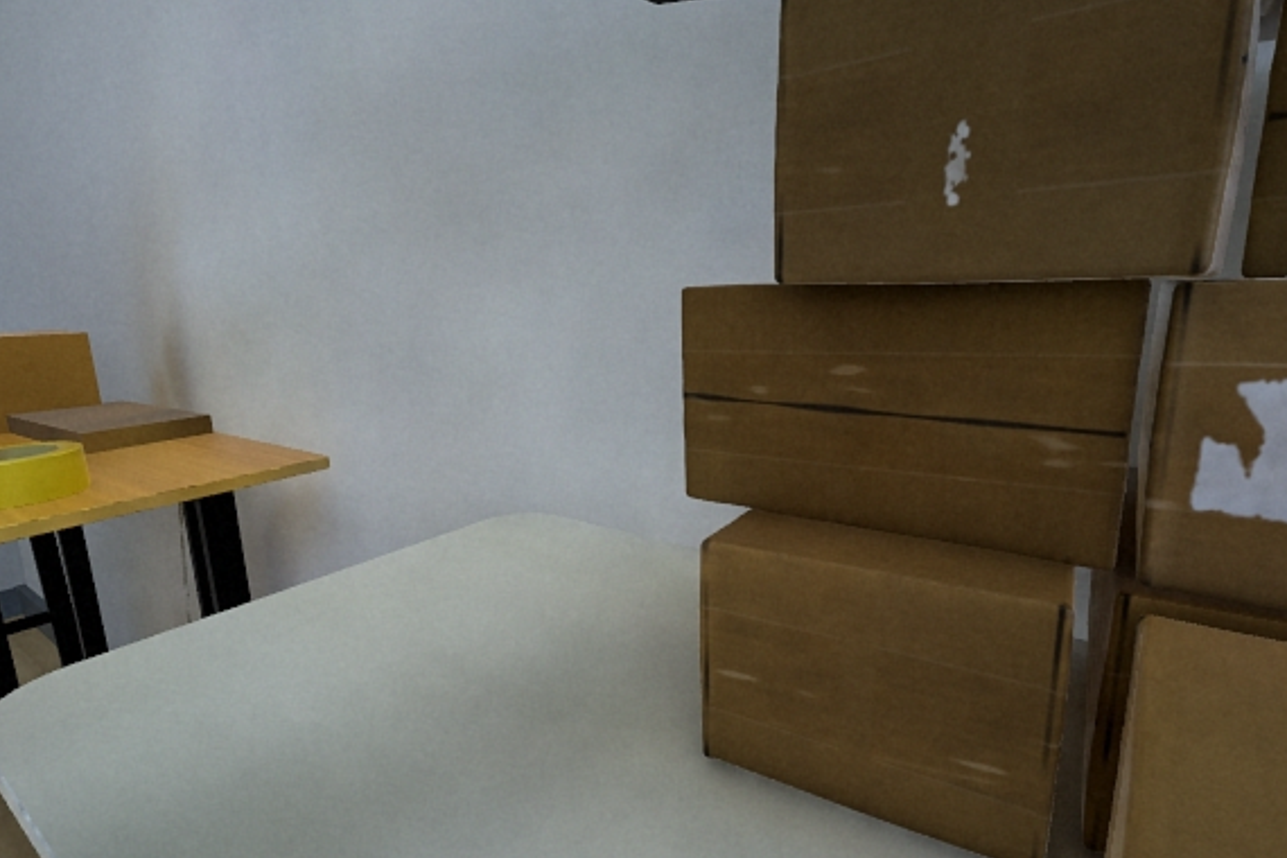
> Identify whichever of the brown cardboard parcel at pixel (x=1107, y=39) and the brown parcel at pixel (x=920, y=642) lies farther from the camera.
The brown parcel lies farther out.
> what is distance between the brown cardboard parcel at pixel (x=1107, y=39) and the brown parcel at pixel (x=920, y=642)
About 0.188 meters, straight-line.
> What does the brown parcel at pixel (x=920, y=642) measure across?
Approximately 0.130 meters.
